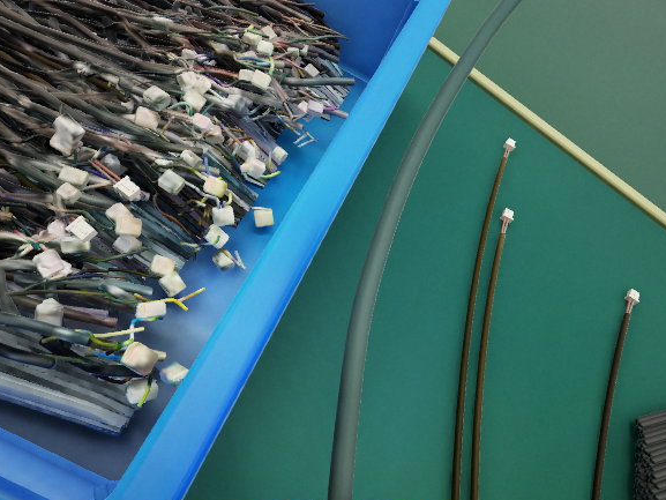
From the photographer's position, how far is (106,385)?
156 millimetres

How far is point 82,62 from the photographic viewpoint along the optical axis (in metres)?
0.182

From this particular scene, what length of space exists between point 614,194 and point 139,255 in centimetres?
29.9

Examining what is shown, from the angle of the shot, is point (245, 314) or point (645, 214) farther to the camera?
point (645, 214)

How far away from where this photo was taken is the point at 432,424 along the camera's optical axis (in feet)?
0.639

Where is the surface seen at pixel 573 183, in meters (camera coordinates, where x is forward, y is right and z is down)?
(0.304, 0.160, -0.044)

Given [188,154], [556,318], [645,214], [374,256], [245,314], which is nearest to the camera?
[374,256]

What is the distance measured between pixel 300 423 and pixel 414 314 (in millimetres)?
75

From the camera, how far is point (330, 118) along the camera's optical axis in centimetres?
26.3

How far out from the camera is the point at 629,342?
24.8 cm

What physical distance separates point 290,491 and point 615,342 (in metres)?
0.190

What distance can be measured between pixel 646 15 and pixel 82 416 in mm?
601

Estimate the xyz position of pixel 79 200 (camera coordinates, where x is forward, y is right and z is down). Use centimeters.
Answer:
(15.9, -8.6, -1.7)

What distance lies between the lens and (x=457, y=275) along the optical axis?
23.9 centimetres

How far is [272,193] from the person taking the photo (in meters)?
0.228

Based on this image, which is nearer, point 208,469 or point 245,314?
point 245,314

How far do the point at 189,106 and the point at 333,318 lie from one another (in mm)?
107

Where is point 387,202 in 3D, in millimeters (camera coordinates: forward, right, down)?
(100, 12, -10)

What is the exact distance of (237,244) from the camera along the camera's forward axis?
209mm

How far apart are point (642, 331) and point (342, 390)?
243mm

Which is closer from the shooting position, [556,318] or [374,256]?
[374,256]

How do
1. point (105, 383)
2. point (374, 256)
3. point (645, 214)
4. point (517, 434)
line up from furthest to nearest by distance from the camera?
point (645, 214)
point (517, 434)
point (105, 383)
point (374, 256)

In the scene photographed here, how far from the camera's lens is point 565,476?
19.9 centimetres
